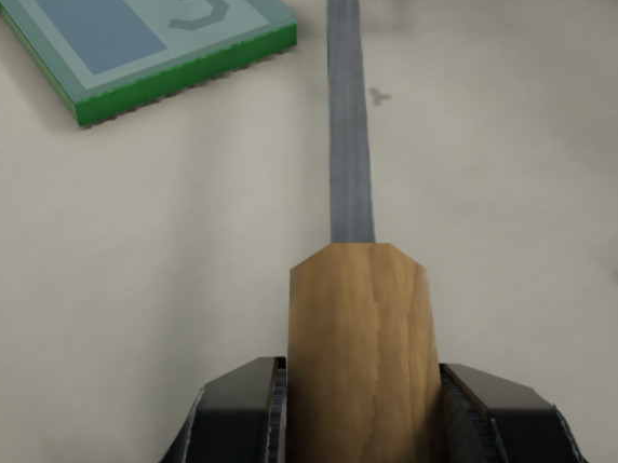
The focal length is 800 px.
Input: depth check: the spot at [179, 369] beyond the spot at [134, 159]? Write 1 for yes and 0 for no.
Output: 0
Input: Compute the depth of the spot at [462, 398] in camera coordinates. A rough figure will do.
Output: 9 centimeters
Input: How far is the utensil seen at [338, 366] to the spot at [134, 159]? A rough figure will do.
Output: 11 centimeters
Input: Need depth of the utensil seen at [338, 366] from the camera. A rough figure will do.
Output: 9 centimeters
